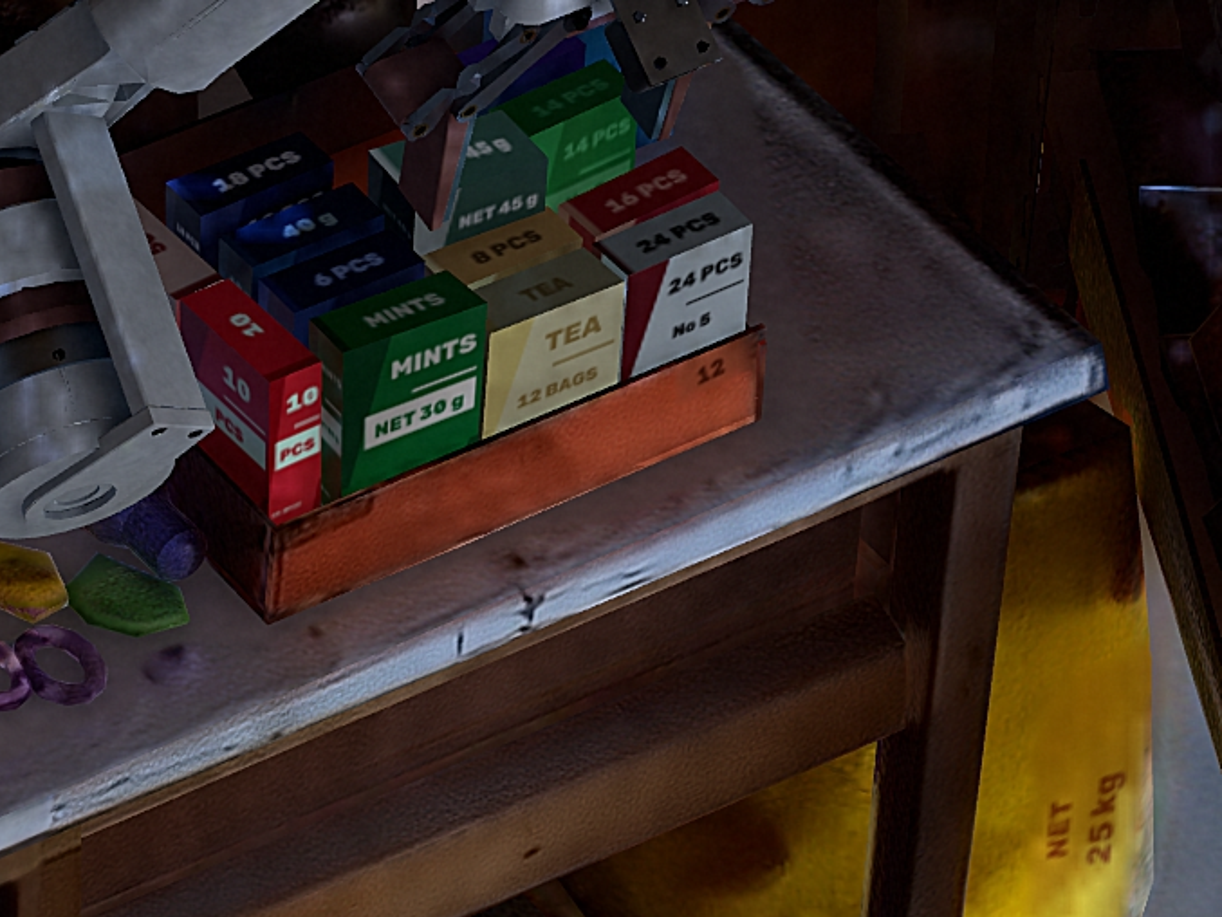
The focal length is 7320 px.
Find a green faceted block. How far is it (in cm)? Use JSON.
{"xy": [112, 583], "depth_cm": 248.6}
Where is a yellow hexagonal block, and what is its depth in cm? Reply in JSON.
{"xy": [13, 578], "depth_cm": 248.1}
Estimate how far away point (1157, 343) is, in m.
3.257
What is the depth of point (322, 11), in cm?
266.3
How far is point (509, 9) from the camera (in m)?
2.275
